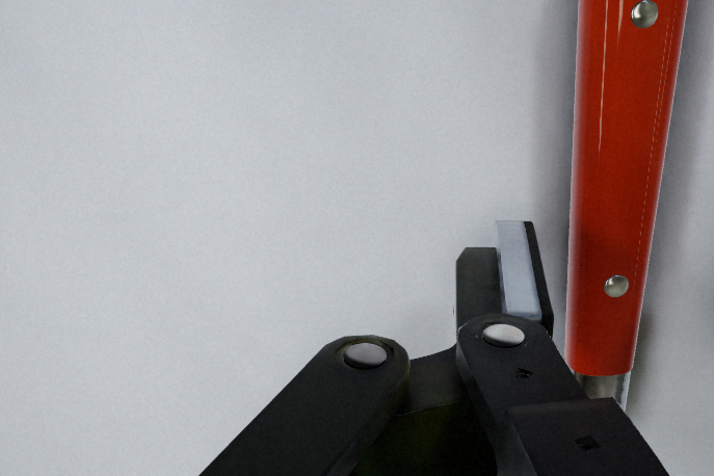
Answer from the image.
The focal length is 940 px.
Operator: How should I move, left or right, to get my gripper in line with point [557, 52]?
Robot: Left, that's it.
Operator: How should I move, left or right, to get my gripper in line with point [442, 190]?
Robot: Left, that's it.
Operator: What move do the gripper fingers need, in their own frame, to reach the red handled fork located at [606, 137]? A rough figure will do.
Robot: The move is 0.00m left, 0.02m up and 0.01m forward.
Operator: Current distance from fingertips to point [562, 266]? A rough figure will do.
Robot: approx 0.02m
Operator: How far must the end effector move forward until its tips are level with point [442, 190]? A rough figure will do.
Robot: 0.02m or so.
